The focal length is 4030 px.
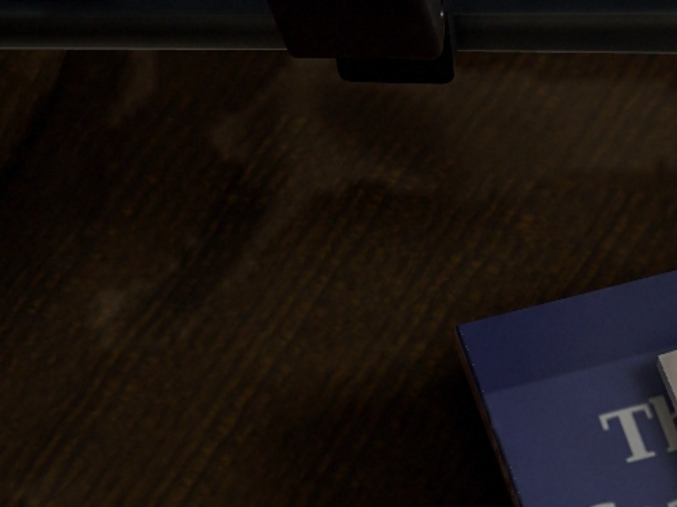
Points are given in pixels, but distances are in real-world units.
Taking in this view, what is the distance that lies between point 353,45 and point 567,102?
0.14 meters

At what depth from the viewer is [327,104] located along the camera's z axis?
0.81 meters

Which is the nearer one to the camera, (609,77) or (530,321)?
(530,321)

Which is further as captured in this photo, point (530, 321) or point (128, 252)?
point (128, 252)

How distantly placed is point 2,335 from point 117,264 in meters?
0.03

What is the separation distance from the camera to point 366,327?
0.78 metres

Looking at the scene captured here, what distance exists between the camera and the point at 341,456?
0.77 m

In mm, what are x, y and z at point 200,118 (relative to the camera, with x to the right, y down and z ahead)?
(-28, -27, 817)

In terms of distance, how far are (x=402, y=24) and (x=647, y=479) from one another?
0.370 ft

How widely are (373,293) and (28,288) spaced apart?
0.07 metres

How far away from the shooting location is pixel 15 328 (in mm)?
793

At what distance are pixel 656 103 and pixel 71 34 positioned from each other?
5.09 inches

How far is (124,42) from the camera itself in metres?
0.75

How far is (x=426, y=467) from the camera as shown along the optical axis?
2.529 feet

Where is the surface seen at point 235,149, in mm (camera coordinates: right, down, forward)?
(-21, -21, 812)

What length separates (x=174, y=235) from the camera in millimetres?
803

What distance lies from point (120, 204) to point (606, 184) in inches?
3.83

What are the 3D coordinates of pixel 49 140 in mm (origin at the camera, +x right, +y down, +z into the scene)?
(-59, -23, 822)

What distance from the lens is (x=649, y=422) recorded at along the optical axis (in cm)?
74.2

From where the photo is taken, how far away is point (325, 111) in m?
0.81
